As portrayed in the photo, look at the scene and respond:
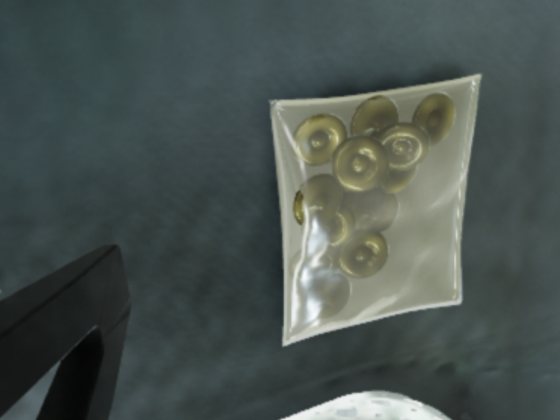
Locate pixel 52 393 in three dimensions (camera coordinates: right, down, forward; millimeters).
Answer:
(-34, 28, 109)

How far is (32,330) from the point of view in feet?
0.293

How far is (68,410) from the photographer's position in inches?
4.23

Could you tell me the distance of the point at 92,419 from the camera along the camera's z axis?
0.110m

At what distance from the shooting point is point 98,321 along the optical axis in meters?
0.111

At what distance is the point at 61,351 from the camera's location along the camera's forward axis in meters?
0.098

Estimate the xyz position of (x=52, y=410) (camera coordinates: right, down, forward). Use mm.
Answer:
(-34, 30, 108)

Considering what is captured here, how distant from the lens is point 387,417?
207 mm

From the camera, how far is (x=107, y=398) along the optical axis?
0.115 meters

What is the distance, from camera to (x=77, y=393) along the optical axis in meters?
0.109

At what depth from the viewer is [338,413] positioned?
0.228 meters

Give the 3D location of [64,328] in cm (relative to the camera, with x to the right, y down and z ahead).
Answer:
(-2.9, 1.6, 9.8)
